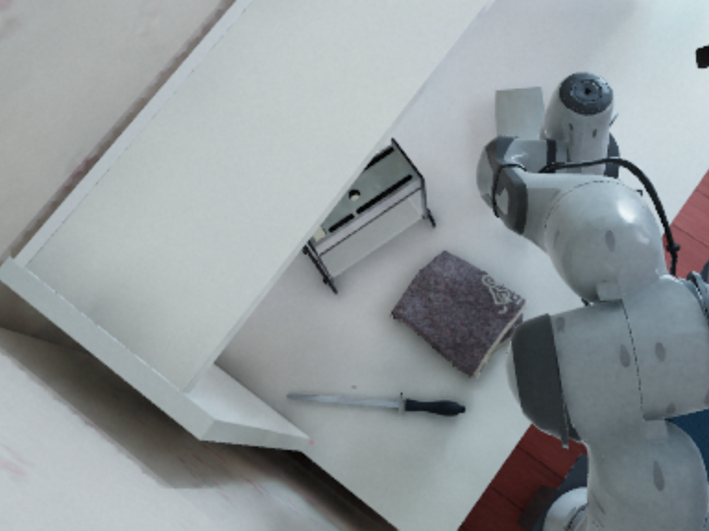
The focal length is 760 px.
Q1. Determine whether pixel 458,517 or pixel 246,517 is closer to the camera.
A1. pixel 246,517

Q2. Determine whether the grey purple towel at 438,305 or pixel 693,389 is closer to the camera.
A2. pixel 693,389

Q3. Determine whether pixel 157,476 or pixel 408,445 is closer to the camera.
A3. pixel 157,476

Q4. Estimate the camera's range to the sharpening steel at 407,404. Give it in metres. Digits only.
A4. 1.26

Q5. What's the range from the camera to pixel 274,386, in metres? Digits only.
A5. 1.31

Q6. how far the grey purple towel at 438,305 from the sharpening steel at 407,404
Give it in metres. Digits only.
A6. 0.17

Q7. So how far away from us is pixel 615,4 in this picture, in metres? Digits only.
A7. 1.42

